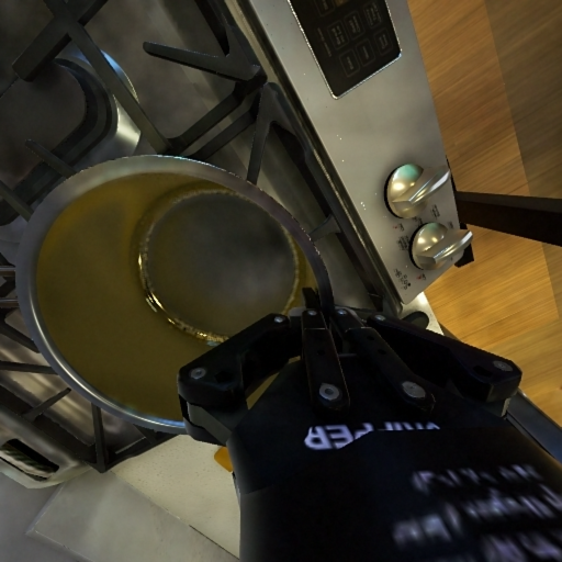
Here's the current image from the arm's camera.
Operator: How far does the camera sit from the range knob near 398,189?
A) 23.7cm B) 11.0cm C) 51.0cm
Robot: A
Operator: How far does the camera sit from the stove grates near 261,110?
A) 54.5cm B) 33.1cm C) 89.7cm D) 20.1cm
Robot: D
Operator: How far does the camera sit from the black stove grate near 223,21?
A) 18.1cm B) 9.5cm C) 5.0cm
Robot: A
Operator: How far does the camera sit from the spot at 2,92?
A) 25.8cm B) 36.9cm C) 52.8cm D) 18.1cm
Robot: A
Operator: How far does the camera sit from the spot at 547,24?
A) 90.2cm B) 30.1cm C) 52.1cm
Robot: A
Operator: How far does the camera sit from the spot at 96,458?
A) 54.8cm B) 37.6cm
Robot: B
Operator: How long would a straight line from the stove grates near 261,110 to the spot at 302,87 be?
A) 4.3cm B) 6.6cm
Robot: A
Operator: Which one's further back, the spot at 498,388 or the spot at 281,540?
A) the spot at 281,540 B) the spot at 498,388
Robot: B
